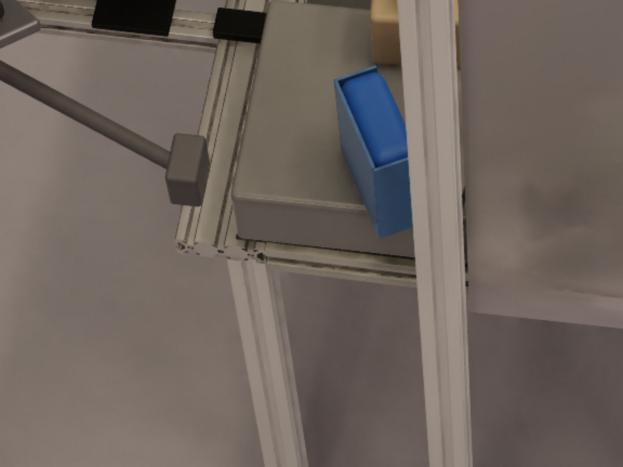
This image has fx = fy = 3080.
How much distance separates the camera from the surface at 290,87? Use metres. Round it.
3.0
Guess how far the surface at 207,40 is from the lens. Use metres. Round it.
3.1
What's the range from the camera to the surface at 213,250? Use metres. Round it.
3.0
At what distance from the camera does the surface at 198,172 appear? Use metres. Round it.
2.8
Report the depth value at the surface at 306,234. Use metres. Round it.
3.0
